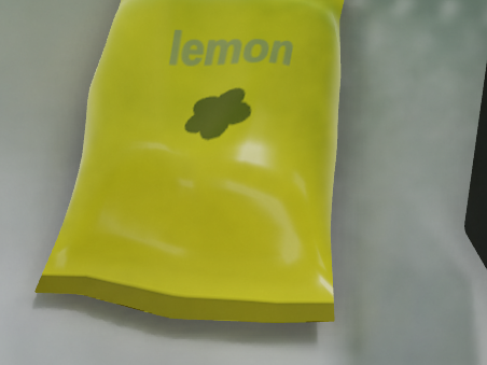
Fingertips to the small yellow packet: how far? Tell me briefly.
The gap is 0.020 m.
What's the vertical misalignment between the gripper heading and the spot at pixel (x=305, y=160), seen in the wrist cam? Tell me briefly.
It's 0.008 m down.
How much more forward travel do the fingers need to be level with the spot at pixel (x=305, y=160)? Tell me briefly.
Approx. 0.008 m.
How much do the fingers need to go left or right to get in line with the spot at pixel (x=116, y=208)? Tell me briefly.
Roughly 0.013 m to the left.
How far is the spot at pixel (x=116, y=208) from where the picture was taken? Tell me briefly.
It's about 0.105 m away.
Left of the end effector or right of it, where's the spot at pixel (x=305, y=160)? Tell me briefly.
Right.
